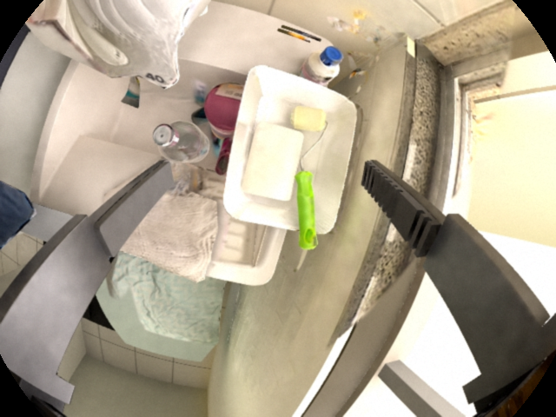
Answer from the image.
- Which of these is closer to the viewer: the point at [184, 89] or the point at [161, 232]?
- the point at [161, 232]
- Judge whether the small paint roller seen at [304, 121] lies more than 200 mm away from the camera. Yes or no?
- yes
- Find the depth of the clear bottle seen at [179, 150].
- 298 mm
